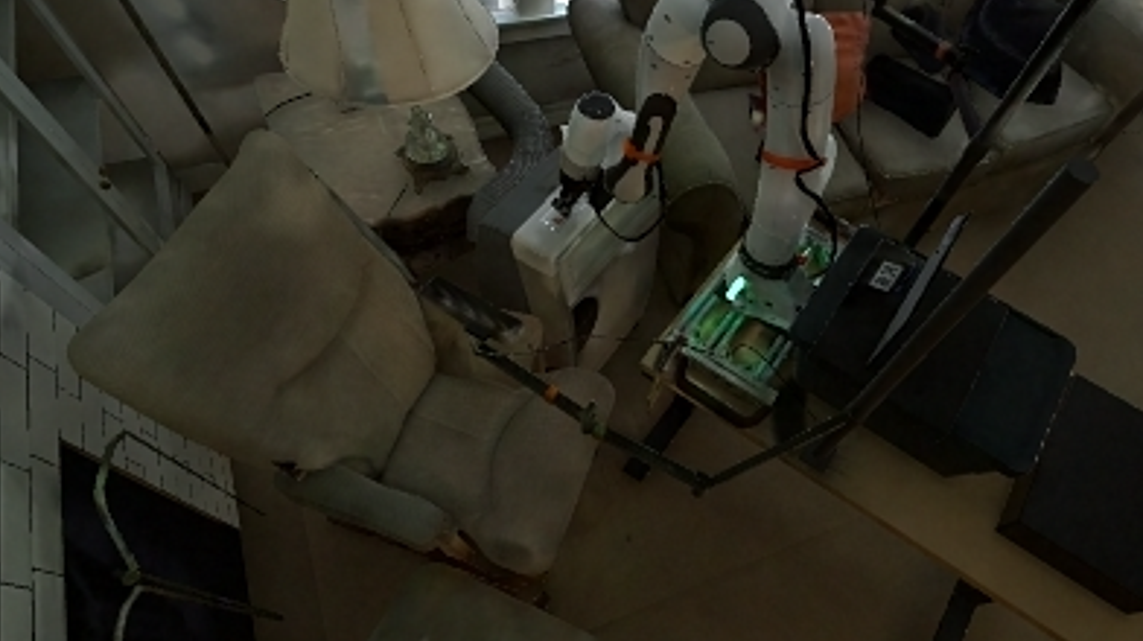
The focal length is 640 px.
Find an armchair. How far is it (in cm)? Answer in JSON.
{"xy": [409, 438], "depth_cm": 166.1}
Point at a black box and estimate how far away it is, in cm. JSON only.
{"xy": [1109, 543], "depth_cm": 126.8}
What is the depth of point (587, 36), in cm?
207.9
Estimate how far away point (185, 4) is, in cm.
187.4
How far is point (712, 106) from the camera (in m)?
2.266
